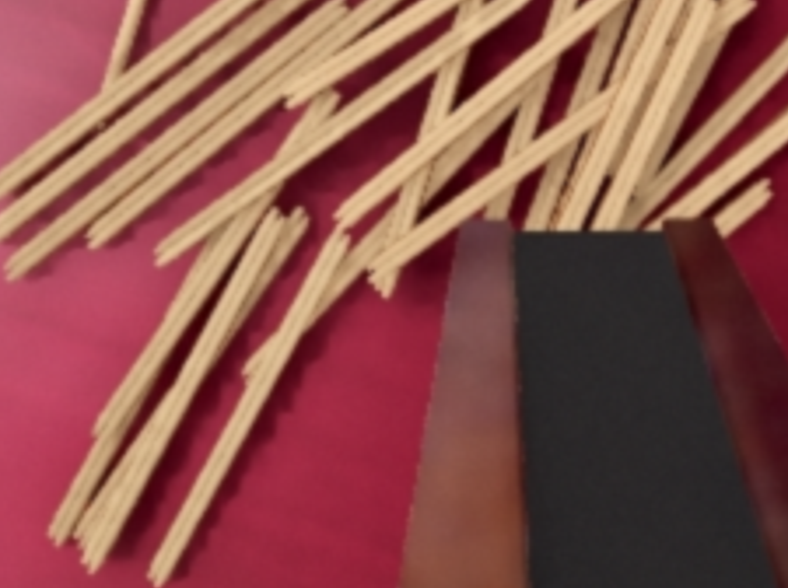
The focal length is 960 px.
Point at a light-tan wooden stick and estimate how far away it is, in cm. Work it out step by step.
Position in the image: (113, 512)
Edges: (91, 563), (276, 219)
Apparent span = √((276 − 91)² + (563 − 219)²) = 391 px
True span ≈ 5.2 cm
Distance from the camera = focal length × true span ÷ apparent span = 960 × 5.2 ÷ 391 = 12.8 cm
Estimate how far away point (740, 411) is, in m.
0.063
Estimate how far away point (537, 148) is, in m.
0.118
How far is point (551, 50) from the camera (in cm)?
11.7
